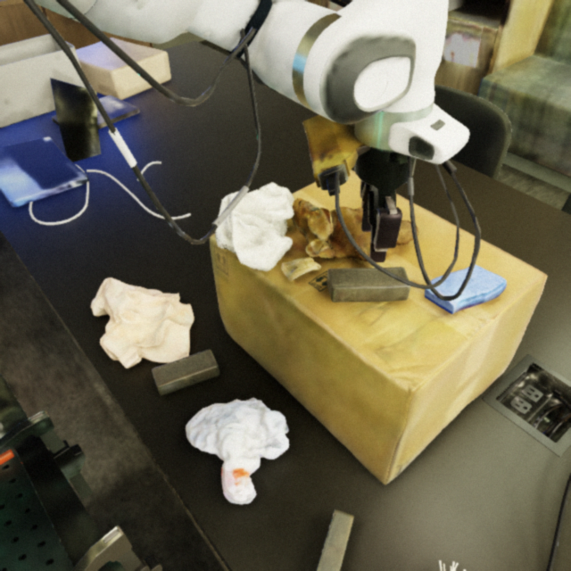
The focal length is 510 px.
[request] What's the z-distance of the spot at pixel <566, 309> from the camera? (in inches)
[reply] Roughly 44.4 in
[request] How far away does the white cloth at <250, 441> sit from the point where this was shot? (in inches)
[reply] Roughly 33.5 in
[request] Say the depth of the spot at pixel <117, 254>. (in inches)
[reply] Roughly 51.1 in
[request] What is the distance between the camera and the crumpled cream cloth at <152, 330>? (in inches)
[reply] Roughly 41.3 in
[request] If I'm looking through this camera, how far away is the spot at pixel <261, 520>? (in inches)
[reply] Roughly 31.9 in
